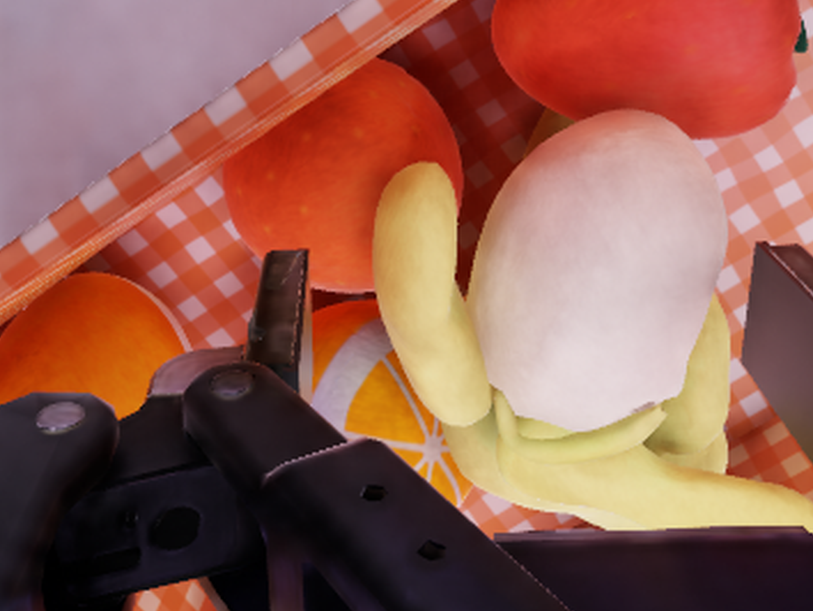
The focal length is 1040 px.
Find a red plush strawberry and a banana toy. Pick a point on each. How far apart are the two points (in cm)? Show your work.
Red plush strawberry: pixel (722, 3), depth ≈ 17.0 cm
Banana toy: pixel (612, 391), depth ≈ 17.5 cm
Difference in the image plane ≈ 6.7 cm
Depth difference = 17.5 - 17.0 = 0.5 cm
Total distance = √(difference in the image plane² + depth difference²) = √(6.7² + 0.5²) = 6.7 cm
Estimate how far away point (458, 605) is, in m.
0.08
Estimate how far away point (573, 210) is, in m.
0.16
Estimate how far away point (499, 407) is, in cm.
18.8
